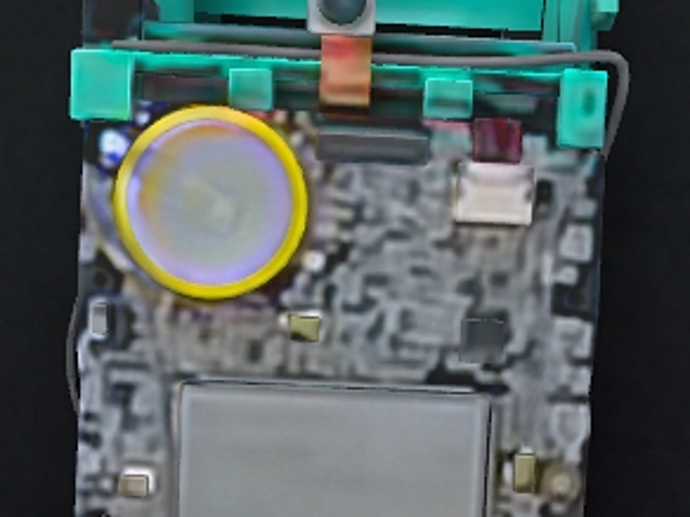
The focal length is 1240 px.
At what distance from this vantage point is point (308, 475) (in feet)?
0.527

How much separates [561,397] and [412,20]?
78mm

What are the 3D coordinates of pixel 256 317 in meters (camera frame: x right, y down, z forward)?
(-0.011, 0.008, 0.162)

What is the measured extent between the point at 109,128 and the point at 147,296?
2.2cm

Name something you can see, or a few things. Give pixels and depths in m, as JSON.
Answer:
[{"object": "board", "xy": [261, 303], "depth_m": 0.162}]

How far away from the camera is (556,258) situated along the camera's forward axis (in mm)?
160

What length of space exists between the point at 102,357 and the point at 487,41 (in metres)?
0.065

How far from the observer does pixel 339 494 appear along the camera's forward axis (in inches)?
6.33

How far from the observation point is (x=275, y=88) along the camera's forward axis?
0.532 ft

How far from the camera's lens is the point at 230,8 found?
0.211 meters

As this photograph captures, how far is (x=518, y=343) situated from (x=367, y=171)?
0.098ft

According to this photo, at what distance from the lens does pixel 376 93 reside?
6.37 inches

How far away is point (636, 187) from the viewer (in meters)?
0.204

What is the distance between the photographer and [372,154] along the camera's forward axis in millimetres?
159

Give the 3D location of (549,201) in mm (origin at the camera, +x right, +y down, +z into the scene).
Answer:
(27, -7, 160)
